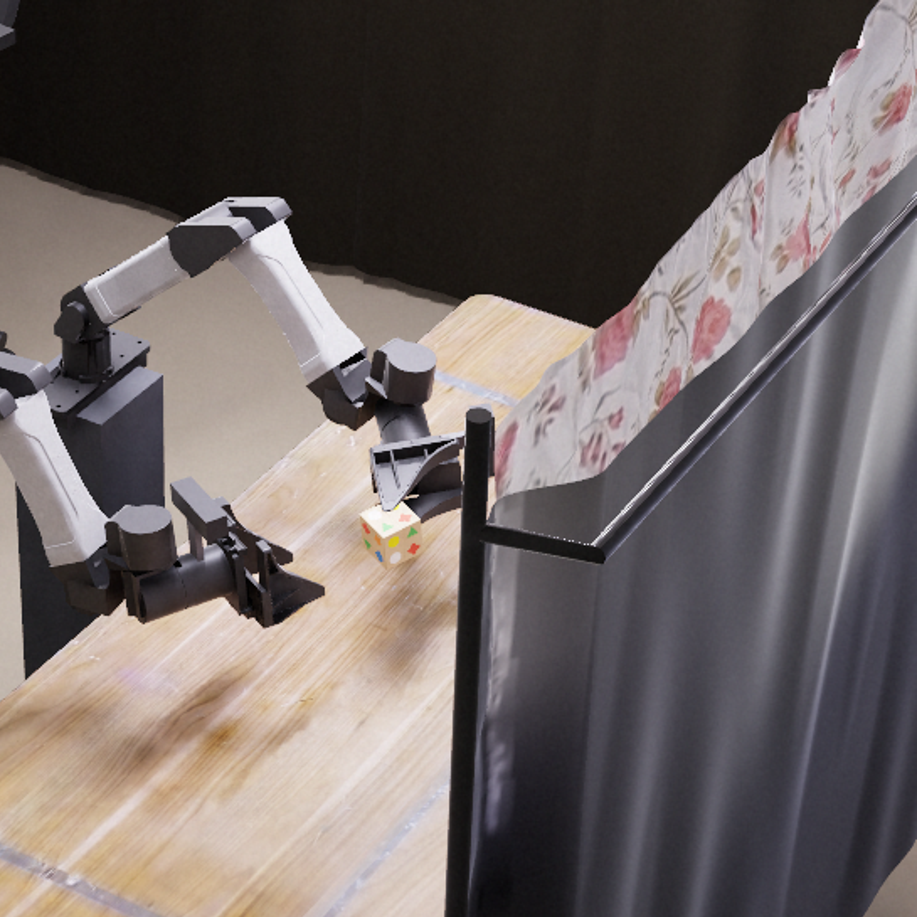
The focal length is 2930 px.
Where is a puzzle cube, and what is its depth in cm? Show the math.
Location: (397, 529)
Endpoints: (377, 505), (405, 559)
Span in the image = sqrt((405 - 377)**2 + (559 - 505)**2) = 61 px
True span ~ 6.8 cm
Depth = focal length * true span / span in the image = 2930 * 6.8 / 61 = 326.6 cm
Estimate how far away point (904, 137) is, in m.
2.97
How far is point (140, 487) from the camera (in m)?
3.83
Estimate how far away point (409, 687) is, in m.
3.26
